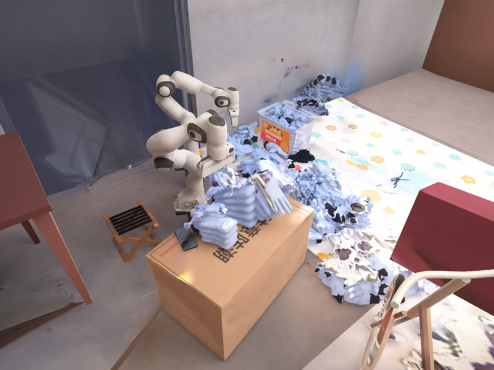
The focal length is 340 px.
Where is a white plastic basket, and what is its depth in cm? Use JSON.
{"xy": [275, 132], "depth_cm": 310.5}
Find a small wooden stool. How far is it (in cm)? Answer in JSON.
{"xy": [129, 222], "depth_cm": 211.3}
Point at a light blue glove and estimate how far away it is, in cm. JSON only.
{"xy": [220, 178], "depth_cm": 149.3}
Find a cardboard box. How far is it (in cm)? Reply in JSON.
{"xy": [201, 296], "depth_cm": 143.3}
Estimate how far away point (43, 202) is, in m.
1.38
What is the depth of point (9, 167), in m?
1.57
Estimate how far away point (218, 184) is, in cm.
149.2
